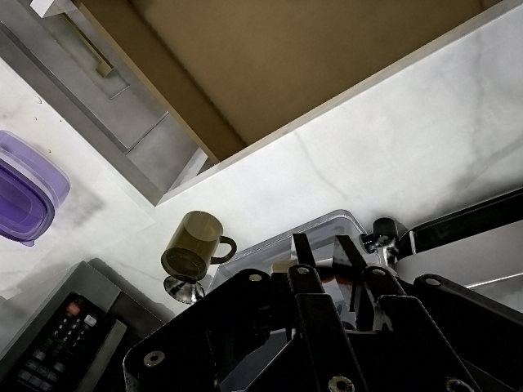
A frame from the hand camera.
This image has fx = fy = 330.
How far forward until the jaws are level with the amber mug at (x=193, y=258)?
About 0.253 metres
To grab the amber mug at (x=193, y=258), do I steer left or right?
Left
